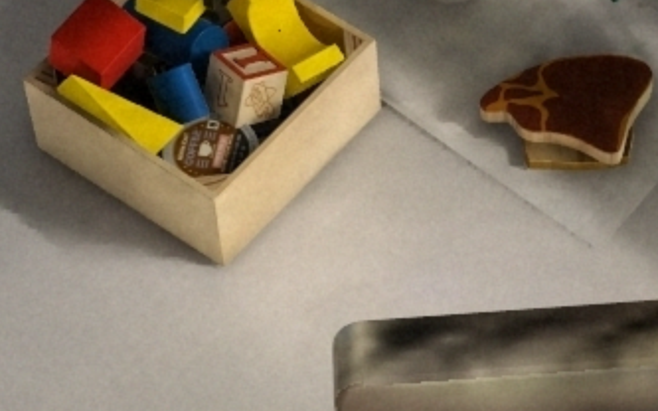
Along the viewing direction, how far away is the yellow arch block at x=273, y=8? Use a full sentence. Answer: In this image, the depth of the yellow arch block at x=273, y=8 is roughly 5.0 ft.
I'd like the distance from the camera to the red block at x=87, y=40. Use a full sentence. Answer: The red block at x=87, y=40 lies at roughly 4.9 ft from the camera.
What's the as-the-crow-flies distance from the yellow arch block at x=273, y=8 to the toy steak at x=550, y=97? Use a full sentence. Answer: The actual distance between the yellow arch block at x=273, y=8 and the toy steak at x=550, y=97 is close to 0.5 ft.
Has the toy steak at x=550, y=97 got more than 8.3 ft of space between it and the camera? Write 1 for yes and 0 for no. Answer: 0
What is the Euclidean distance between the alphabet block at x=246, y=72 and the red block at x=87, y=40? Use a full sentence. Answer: The Euclidean distance from the alphabet block at x=246, y=72 to the red block at x=87, y=40 measures 0.3 ft.
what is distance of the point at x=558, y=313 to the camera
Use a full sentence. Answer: The range from the camera to the point at x=558, y=313 is 3.4 ft.
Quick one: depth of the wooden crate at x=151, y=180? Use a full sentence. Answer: In this image, the depth of the wooden crate at x=151, y=180 is roughly 4.9 ft.
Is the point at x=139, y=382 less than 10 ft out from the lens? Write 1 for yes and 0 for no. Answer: 1
